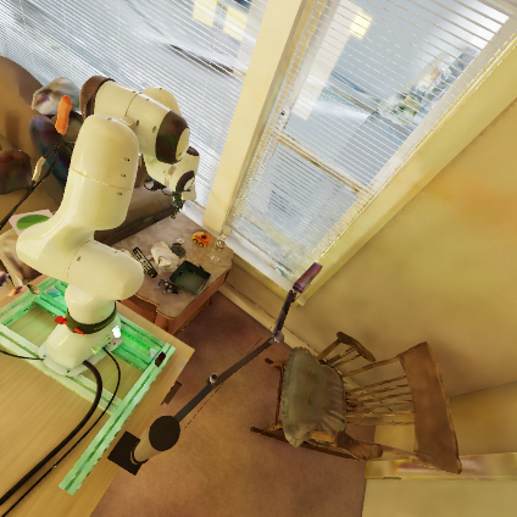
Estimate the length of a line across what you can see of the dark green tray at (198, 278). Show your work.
Physical size: about 17.4 cm
Opposite edges: (175, 269), (203, 285)
Size in the image = sqrt((203 - 175)^2 + (285 - 269)^2) = 32 px
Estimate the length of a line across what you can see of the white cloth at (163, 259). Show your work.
Physical size: about 16.0 cm
Opposite edges: (151, 251), (176, 268)
Size in the image = sqrt((176 - 151)^2 + (268 - 251)^2) = 30 px
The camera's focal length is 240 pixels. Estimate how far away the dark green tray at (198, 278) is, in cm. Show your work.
Depth = focal length * physical size / size in the image = 240 * 17.4 / 32 = 130.5 cm
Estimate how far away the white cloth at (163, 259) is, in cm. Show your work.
Depth = focal length * physical size / size in the image = 240 * 16.0 / 30 = 128.0 cm
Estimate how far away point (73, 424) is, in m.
0.655
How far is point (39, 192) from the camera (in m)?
1.458
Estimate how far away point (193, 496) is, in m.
1.240
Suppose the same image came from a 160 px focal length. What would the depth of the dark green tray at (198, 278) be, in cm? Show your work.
Depth = focal length * physical size / size in the image = 160 * 17.4 / 32 = 87.0 cm
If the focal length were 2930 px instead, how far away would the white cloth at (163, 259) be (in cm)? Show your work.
Depth = focal length * physical size / size in the image = 2930 * 16.0 / 30 = 1562.7 cm
